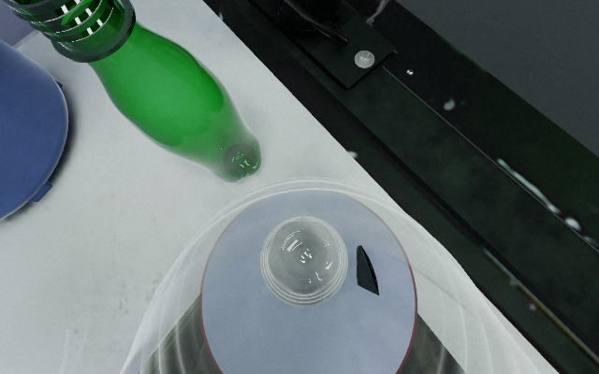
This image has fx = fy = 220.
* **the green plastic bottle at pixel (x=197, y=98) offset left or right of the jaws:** Left by 5.3 cm
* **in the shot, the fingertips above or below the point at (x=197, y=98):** Below
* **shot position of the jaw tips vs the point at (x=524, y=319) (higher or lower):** Higher
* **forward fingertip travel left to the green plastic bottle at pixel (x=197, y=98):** 2.6 cm
